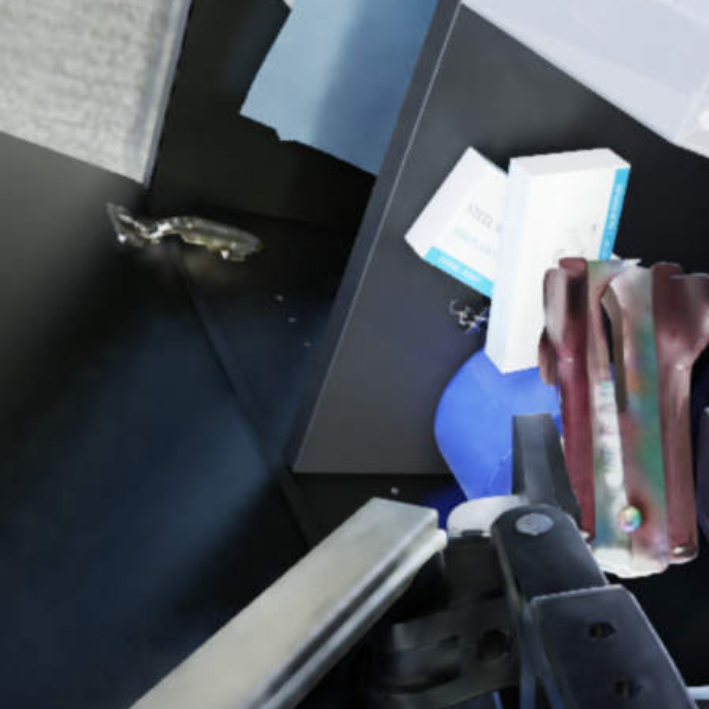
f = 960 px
Q: What is the depth value of the dark red staple remover near (643,436)?
A: ~6.5 inches
Q: Looking at this photo, is the point at (460,547) or the point at (163,482) farther from where the picture was taken?
A: The point at (163,482)
Q: What is the depth value of the point at (390,668)?
A: ~4.7 inches
Q: How far is the point at (706,199) from me, looking through this camera?
A: ~21.2 inches
Q: Which one is farther, camera-wise: the point at (436,348) or the point at (610,262)?
A: The point at (436,348)
Q: What depth would a depth sensor at the camera report for the point at (210,641)?
A: ~3.8 inches
